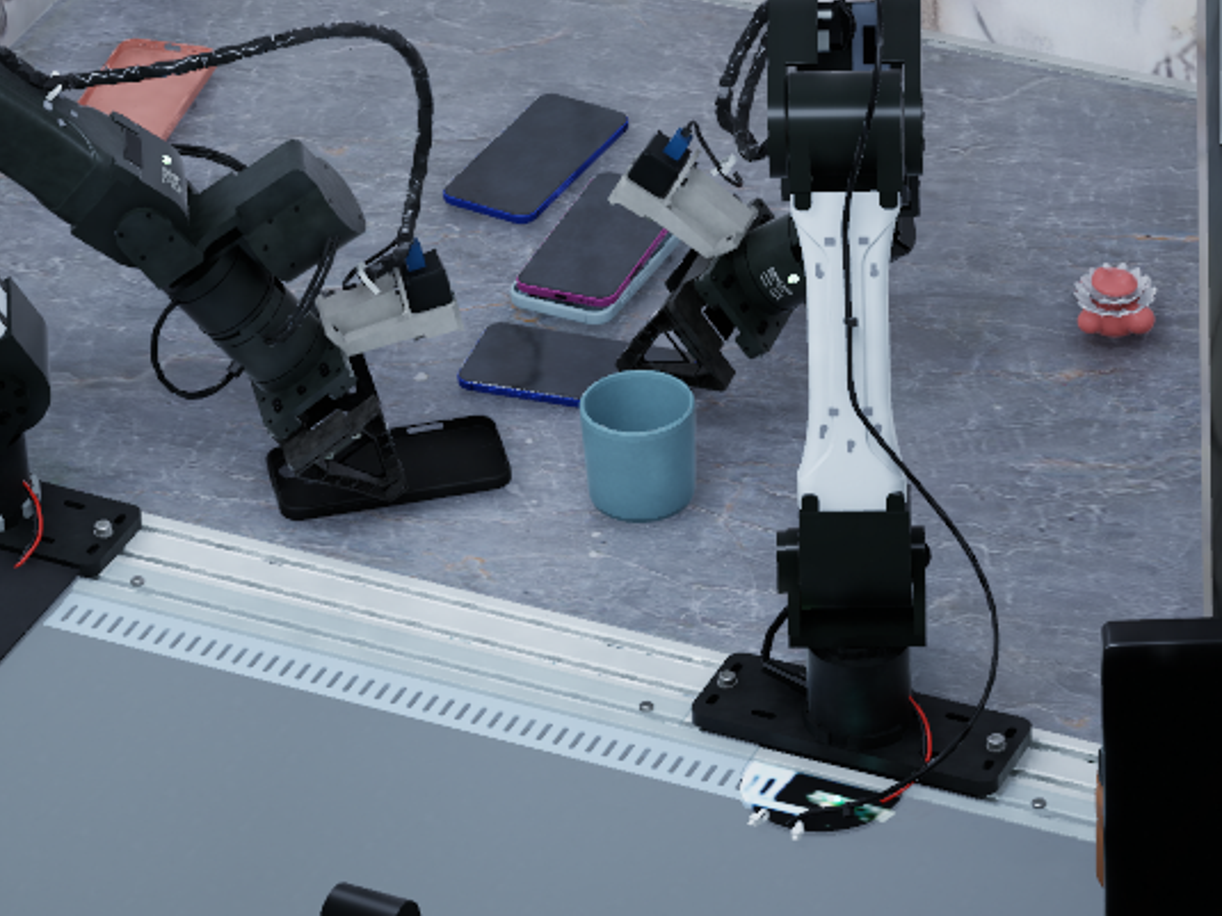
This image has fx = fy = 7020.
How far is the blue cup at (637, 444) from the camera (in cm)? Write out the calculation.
Physical size ≈ 9.8 cm
Opposite edges: (637, 370), (637, 522)
Size in pixels = 522 − 370 = 152 px
Distance from the camera = focal length × physical size / size in pixels = 7020 × 9.8 / 152 = 452.6 cm
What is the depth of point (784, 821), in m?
4.176
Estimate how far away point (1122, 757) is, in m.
3.493
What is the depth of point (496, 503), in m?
4.473
